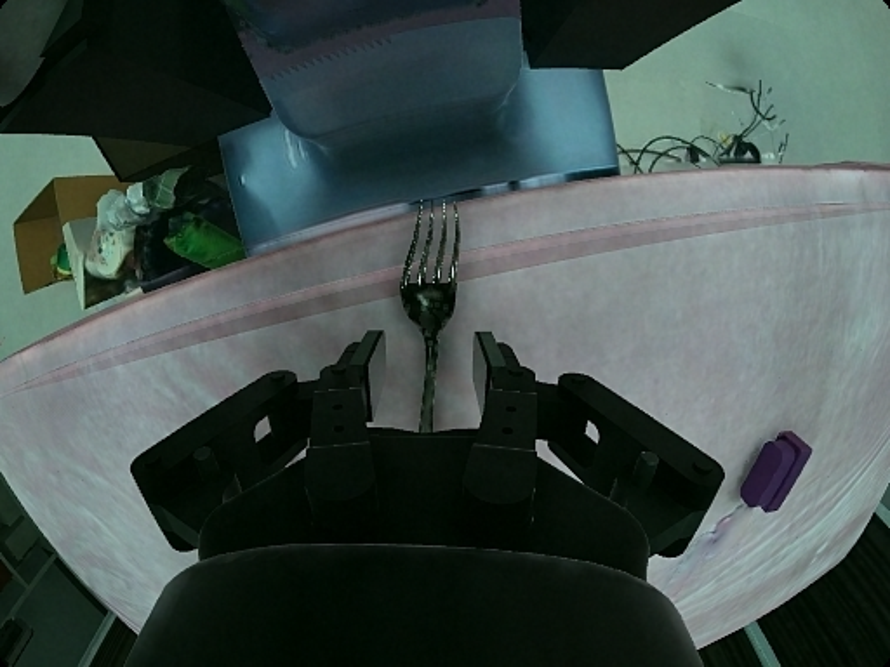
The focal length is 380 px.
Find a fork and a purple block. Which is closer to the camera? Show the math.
Fork: at (431, 308), depth ≈ 16.4 cm
Purple block: at (765, 488), depth ≈ 20.1 cm
Depths: 16.4 < 20.1
Answer: fork
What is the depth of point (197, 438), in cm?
7.4
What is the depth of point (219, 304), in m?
0.187
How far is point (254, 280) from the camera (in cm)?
18.3
